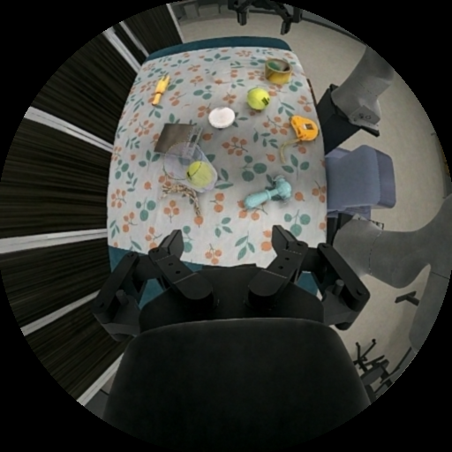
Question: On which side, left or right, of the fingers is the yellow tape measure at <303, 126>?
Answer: The yellow tape measure at <303, 126>? right.

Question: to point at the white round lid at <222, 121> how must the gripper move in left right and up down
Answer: That's 0.8 cm to the left and 20.0 cm up.

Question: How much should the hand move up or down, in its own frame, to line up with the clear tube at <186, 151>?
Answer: The TCP, moving up or down in gripper coordinates to center on the clear tube at <186, 151>, needs to go 9.9 cm up.

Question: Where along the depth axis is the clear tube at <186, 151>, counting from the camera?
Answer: That's 30.0 cm.

